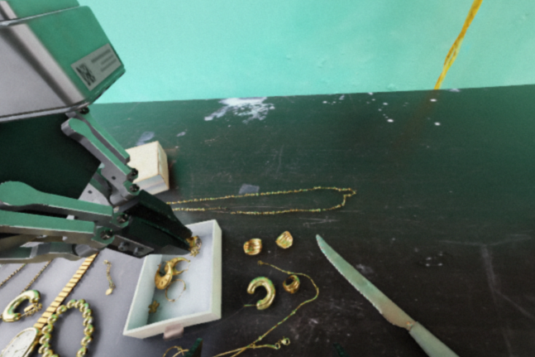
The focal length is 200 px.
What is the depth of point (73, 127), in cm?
10.9
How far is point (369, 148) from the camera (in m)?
0.314
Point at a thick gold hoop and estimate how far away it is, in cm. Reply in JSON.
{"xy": [16, 316], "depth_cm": 17.2}
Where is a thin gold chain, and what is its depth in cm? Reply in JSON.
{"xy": [284, 340], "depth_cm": 15.2}
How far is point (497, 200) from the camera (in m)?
0.231
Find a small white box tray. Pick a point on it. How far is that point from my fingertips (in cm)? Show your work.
Where the fingertips would meet: at (267, 339), depth ≈ 11.8 cm
Small white box tray: at (207, 280), depth ≈ 18.7 cm
Forward = object depth - fingertip depth = 18.7 - 11.8 = 6.9 cm
Right of the fingertips ≈ -6.0 cm
Down from the fingertips ≈ 0.1 cm
Straight-line distance = sqrt(forward^2 + right^2 + down^2) = sqrt(6.9^2 + (-6.0)^2 + 0.1^2) = 9.1 cm
